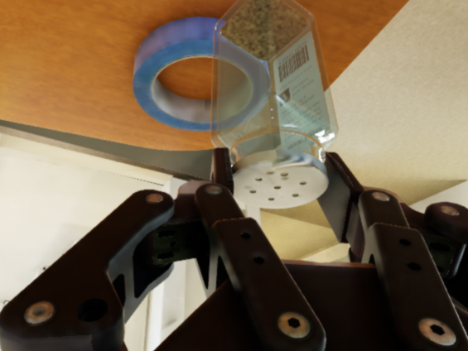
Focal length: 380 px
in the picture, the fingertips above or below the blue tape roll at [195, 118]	below
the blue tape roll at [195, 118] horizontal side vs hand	left
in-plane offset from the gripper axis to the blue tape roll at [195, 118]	left 4.0 centimeters, then down 3.4 centimeters
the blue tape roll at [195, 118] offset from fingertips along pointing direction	16.5 centimeters
